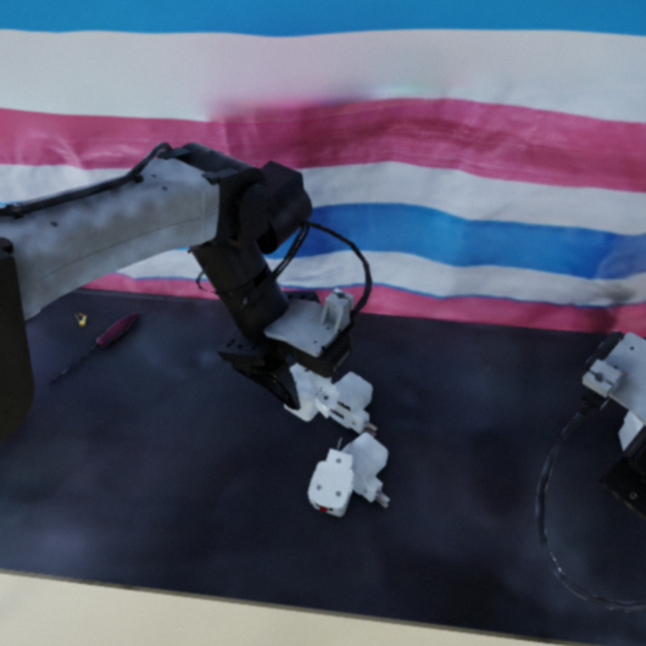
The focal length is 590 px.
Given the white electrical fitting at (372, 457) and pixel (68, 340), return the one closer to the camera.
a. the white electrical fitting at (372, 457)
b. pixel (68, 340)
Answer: a
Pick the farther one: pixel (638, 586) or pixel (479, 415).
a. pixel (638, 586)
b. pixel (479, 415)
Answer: b
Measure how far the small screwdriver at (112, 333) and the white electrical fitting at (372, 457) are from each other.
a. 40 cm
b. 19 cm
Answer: a
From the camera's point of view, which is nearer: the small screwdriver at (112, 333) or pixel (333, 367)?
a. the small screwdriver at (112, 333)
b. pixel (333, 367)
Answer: b
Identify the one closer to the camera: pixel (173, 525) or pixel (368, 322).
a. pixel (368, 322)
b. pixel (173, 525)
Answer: b
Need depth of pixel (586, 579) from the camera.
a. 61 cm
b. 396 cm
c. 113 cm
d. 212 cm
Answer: a
